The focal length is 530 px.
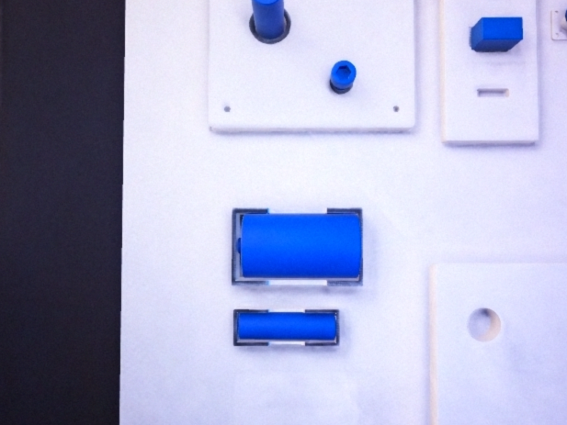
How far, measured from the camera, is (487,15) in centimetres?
28.2

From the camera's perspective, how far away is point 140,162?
0.948 feet

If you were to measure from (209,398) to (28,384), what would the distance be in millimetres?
101

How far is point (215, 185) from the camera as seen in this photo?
11.34 inches

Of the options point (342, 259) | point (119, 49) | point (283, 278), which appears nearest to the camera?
point (342, 259)

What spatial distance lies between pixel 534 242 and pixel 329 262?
11.8cm

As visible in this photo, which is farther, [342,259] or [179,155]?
[179,155]

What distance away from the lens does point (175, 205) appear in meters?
0.288

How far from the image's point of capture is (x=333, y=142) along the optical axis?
0.946 ft

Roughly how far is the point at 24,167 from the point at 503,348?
0.276 meters

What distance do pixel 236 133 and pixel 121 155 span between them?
2.61 inches

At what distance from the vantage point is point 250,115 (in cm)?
28.0

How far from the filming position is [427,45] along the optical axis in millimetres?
290

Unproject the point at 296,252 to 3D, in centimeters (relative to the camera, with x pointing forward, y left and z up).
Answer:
(25.4, -0.6, -1.9)

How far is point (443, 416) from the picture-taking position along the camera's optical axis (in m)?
0.269

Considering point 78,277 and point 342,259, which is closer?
point 342,259

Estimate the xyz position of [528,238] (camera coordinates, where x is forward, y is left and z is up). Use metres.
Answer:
(0.286, -0.133, -0.014)
